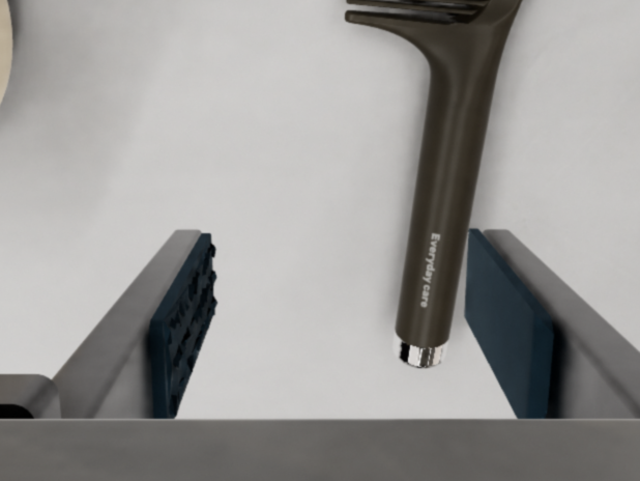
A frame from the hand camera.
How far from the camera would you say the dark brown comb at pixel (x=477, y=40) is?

203 millimetres

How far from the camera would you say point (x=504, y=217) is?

246 millimetres

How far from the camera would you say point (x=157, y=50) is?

227 millimetres

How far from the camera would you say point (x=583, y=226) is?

245 millimetres

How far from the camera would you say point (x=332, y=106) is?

231 millimetres

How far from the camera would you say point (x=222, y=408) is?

302 millimetres

